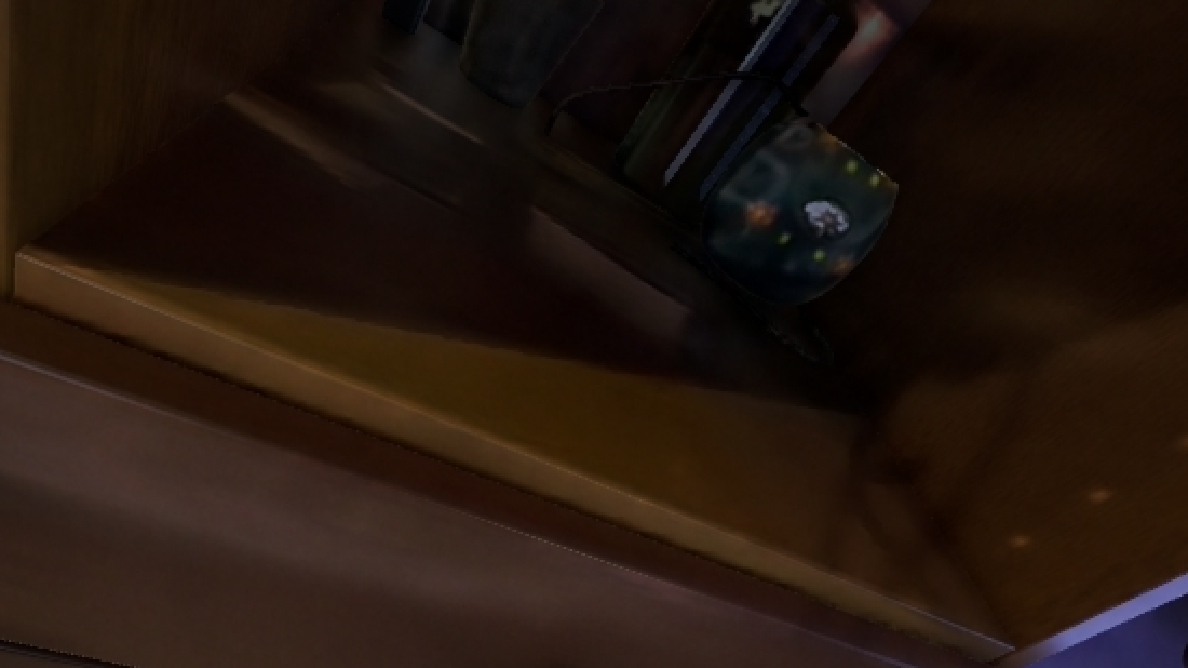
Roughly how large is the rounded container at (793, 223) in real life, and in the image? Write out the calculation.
True size: about 9.6 cm
Opposite edges: (729, 166), (857, 264)
Size in the image = sqrt((857 - 729)^2 + (264 - 166)^2) = 161 px
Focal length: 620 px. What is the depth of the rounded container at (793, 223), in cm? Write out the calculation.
Distance = focal length * true size / size in the image = 620 * 9.6 / 161 = 37.0 cm
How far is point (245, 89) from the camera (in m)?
0.223
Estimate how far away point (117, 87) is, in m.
0.138
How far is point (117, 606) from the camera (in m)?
0.178
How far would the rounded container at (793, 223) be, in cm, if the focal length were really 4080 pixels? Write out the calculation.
Distance = focal length * true size / size in the image = 4080 * 9.6 / 161 = 243.3 cm
